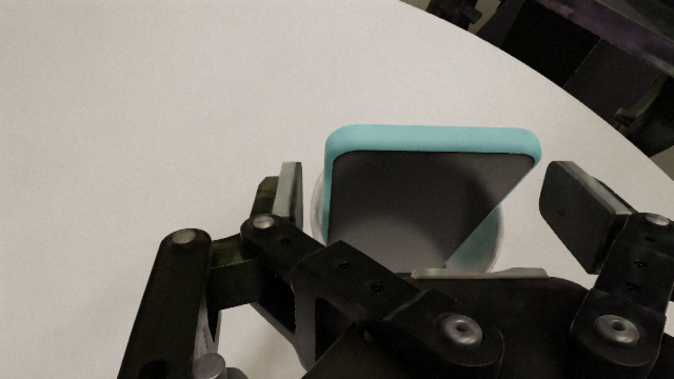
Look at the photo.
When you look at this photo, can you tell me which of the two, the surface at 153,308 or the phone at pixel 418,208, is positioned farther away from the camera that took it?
The phone at pixel 418,208.
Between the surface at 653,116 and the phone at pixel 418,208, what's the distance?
Around 276 millimetres.
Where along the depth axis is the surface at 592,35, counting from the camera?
Around 418 millimetres.
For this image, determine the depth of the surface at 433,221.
Around 191 millimetres.
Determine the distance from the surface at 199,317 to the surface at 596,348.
Around 70 millimetres.
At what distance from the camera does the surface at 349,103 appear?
Around 328 millimetres.
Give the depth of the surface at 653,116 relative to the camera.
Around 344 millimetres.
